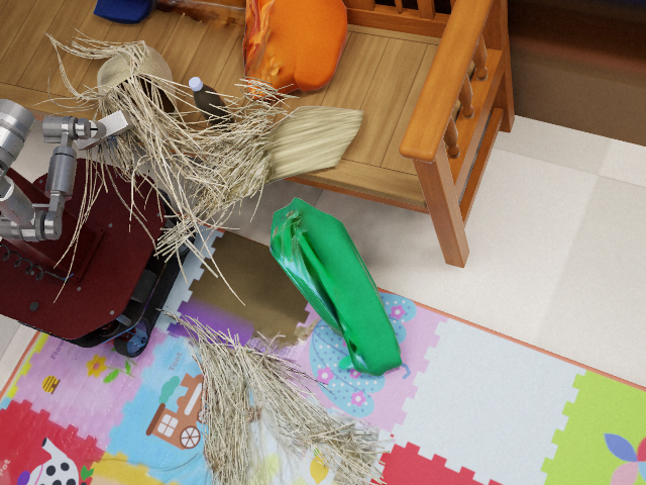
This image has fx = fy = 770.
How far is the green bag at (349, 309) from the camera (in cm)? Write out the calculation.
Real span ≈ 54.5 cm
Endpoints: (287, 205), (386, 371)
Span in the image = √((386 − 287)² + (371 − 205)²) = 193 px
Distance = focal length × real span ÷ span in the image = 770 × 54.5 ÷ 193 = 217.4 cm
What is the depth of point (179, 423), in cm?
232.0
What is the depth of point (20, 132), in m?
1.460
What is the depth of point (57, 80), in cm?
243.0
